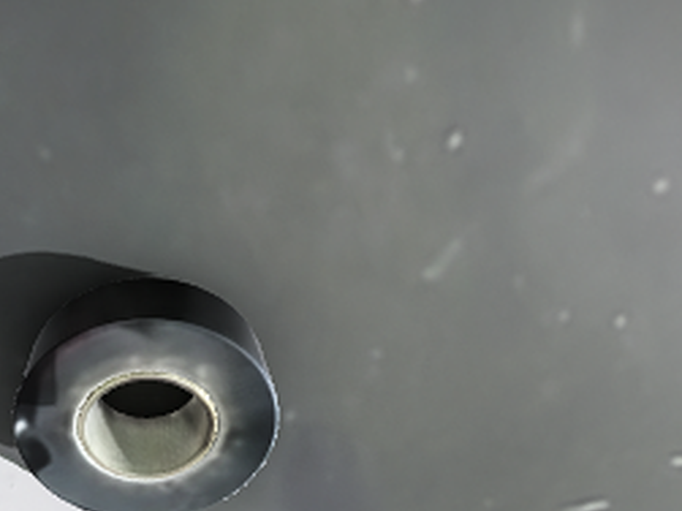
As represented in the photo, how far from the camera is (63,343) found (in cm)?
13.7

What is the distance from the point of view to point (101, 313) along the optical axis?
14.1 cm

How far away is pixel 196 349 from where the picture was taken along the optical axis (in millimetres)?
147

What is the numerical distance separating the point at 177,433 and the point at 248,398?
0.095ft

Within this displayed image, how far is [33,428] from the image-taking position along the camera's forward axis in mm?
146

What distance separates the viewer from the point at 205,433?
162 millimetres

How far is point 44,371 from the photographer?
139 millimetres

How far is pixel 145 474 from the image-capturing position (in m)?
0.161

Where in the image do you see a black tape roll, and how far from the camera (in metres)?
[167, 449], 0.168 metres

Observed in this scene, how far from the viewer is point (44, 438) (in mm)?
148

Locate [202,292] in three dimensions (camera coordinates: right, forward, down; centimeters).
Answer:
(-3.5, 15.9, 0.9)

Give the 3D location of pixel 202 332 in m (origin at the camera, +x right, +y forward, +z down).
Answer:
(-0.032, 0.145, 0.017)

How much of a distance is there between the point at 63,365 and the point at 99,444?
0.029 meters
